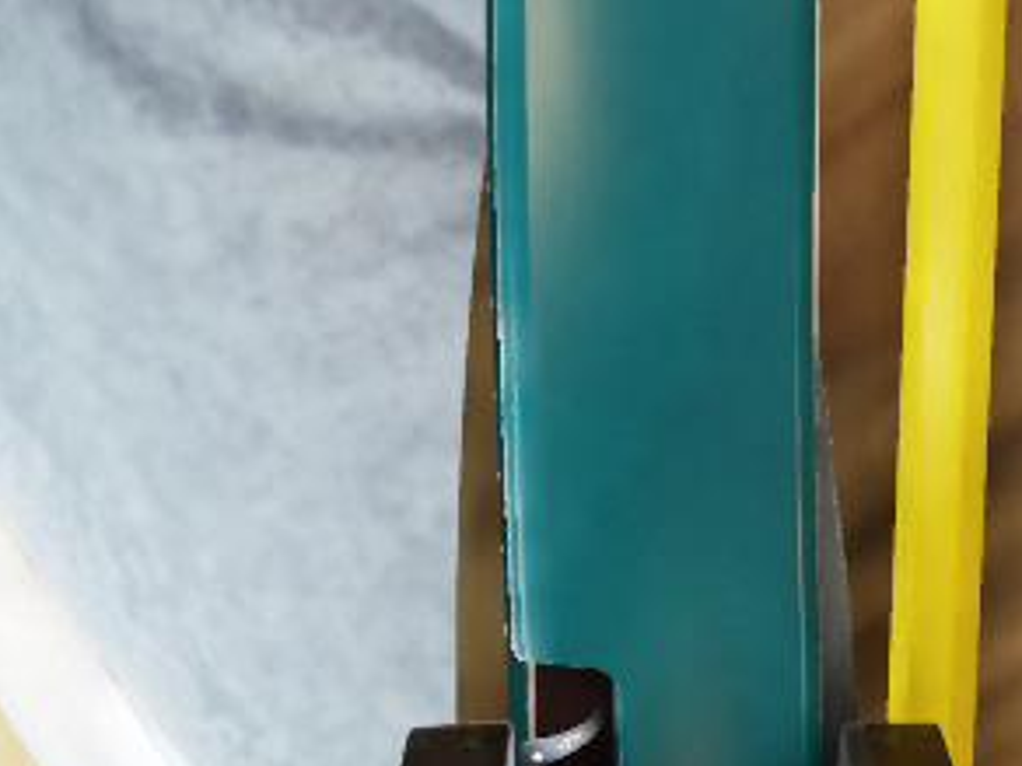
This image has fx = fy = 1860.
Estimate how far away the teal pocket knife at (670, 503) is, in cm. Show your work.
Real size ~ 2.3 cm
Edge pixels: (500, 509), (836, 499)
Apparent size = sqrt((836 - 500)**2 + (509 - 499)**2) = 336 px
Depth = focal length * real size / apparent size = 1860 * 2.3 / 336 = 12.7 cm
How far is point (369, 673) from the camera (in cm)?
63.6
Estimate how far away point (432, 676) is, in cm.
63.8
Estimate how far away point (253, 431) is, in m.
0.63
